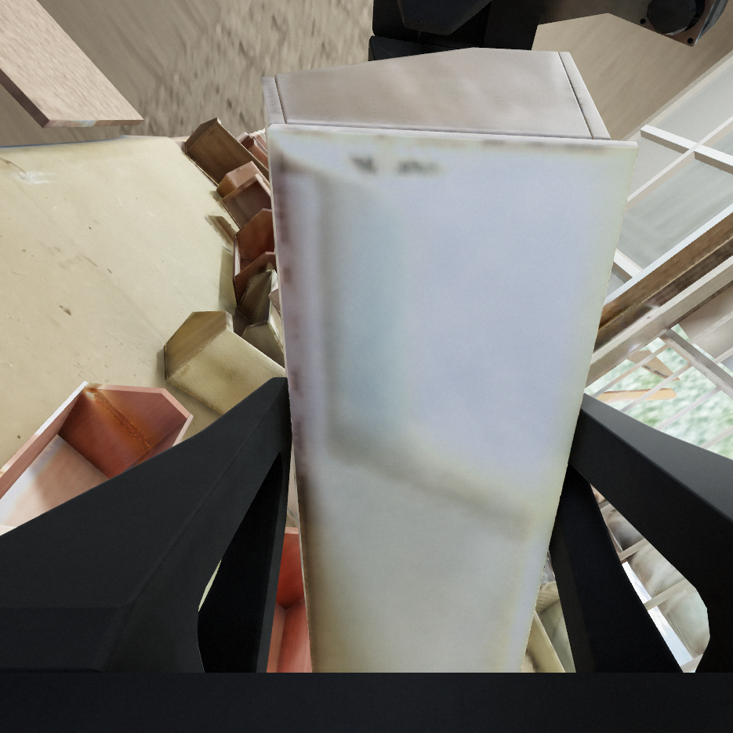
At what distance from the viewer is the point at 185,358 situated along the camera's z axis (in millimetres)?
457

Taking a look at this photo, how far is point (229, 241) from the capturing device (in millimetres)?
764

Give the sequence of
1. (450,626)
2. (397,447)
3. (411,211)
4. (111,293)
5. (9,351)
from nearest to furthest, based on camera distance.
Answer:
1. (411,211)
2. (397,447)
3. (450,626)
4. (9,351)
5. (111,293)

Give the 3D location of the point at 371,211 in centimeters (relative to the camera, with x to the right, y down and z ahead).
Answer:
(0.1, -2.0, 8.6)

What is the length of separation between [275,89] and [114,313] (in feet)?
1.30

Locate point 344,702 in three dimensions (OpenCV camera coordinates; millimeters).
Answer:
(-1, 22, 43)

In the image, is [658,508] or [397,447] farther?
[397,447]

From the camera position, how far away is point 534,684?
1.71 inches

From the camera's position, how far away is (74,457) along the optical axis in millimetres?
337

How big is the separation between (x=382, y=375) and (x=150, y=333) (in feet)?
1.38

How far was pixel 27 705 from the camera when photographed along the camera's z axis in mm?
43

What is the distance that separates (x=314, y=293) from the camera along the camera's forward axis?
94 millimetres

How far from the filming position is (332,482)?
0.371 feet

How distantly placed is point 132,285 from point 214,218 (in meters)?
0.29

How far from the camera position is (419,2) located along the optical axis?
20.5cm

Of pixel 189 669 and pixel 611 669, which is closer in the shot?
pixel 189 669

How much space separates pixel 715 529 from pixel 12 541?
0.212 ft

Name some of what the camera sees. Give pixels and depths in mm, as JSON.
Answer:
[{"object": "pale wooden box", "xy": [433, 488], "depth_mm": 110}]
